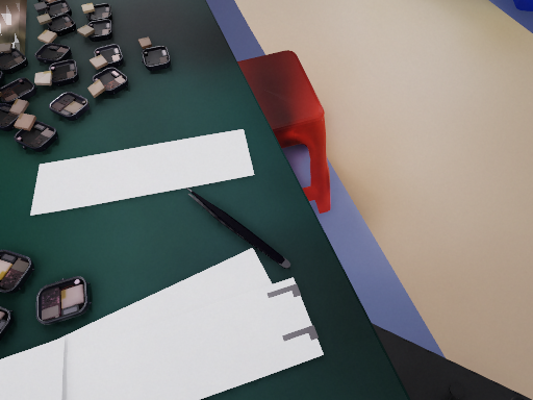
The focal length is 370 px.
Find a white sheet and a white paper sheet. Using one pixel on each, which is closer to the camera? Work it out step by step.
White sheet: pixel (213, 280), depth ~ 35.6 cm
White paper sheet: pixel (110, 178), depth ~ 42.4 cm
Depths: 35.6 < 42.4
Closer: white sheet
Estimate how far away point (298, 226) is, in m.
0.389
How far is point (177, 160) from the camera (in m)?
0.438
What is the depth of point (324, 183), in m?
1.162
